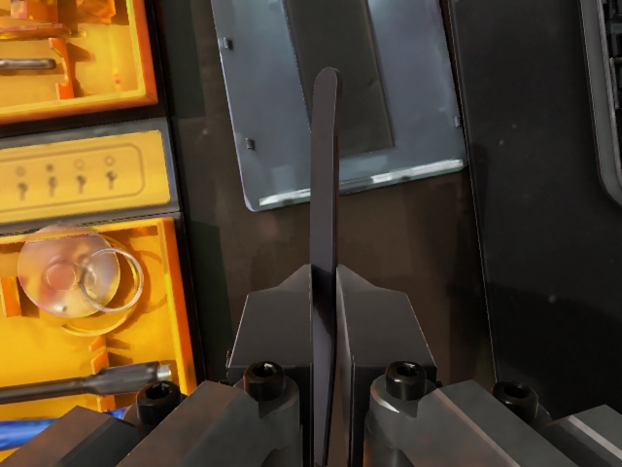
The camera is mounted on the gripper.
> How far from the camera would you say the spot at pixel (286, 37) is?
Close to 7.3 in.
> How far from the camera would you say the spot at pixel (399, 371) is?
Close to 2.7 in.
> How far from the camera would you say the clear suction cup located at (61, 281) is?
Close to 6.8 in.
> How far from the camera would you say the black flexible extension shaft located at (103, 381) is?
Close to 7.0 in.
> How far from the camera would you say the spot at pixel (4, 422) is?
Close to 7.2 in.
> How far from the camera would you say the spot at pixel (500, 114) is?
Close to 7.3 in.
